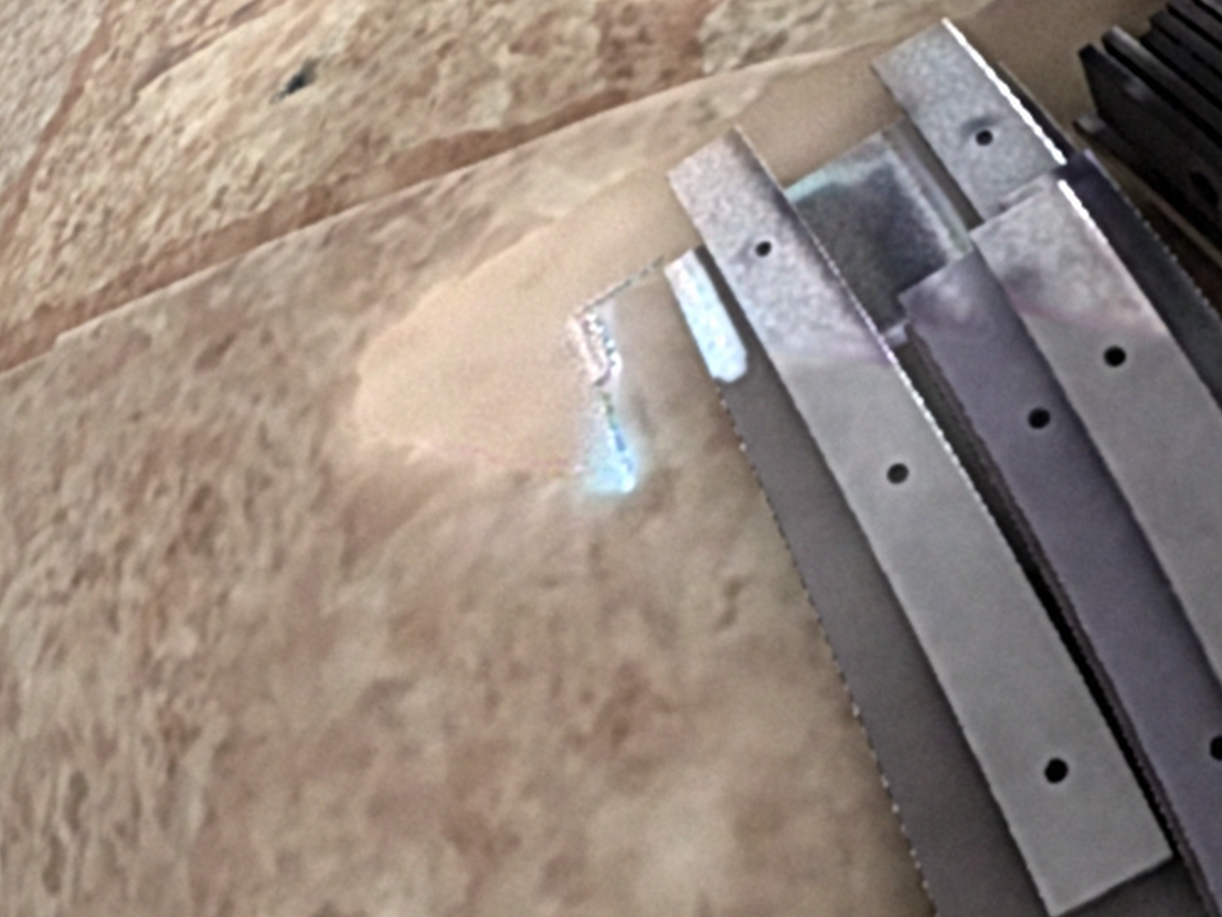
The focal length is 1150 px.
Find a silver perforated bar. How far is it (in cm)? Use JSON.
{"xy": [954, 536], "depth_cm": 19.2}
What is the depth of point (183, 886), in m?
0.30
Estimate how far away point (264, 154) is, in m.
0.65
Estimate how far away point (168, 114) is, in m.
0.76
